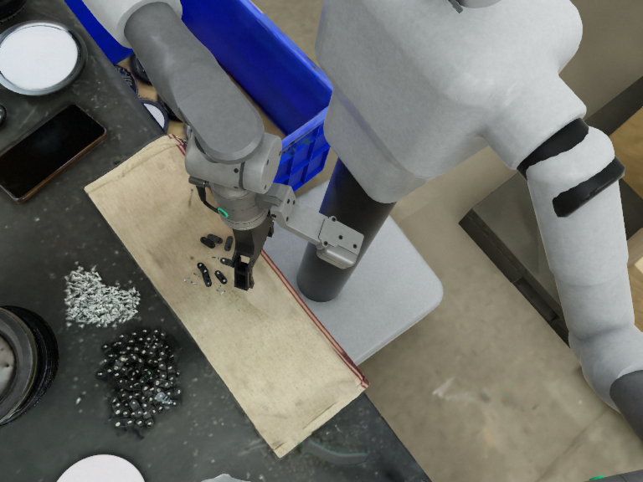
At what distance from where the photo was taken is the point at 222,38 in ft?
5.35

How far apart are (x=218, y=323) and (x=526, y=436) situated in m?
1.31

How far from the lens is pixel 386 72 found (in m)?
0.67

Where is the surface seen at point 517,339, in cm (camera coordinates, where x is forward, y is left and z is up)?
(189.4, -62.8, -31.5)

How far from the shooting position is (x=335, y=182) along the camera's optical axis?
103.9 cm

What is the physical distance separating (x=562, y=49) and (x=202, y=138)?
391 millimetres

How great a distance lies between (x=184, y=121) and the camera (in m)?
0.57

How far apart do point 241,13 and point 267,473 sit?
111.9 centimetres

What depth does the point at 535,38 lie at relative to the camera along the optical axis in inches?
23.79

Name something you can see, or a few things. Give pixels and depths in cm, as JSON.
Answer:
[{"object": "white disc", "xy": [40, 59], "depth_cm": 90.2}, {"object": "black phone", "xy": [68, 124], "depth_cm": 89.5}]

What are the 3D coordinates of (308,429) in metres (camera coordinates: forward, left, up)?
(0.789, 0.017, -0.252)

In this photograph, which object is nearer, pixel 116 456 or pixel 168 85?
pixel 168 85

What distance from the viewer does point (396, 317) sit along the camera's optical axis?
159.4 cm

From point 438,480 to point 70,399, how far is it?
1.24 m

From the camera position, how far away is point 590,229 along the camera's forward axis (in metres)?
0.64

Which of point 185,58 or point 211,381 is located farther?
point 211,381

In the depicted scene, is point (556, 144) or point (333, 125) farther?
point (333, 125)

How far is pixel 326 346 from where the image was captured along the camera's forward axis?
83.6 centimetres
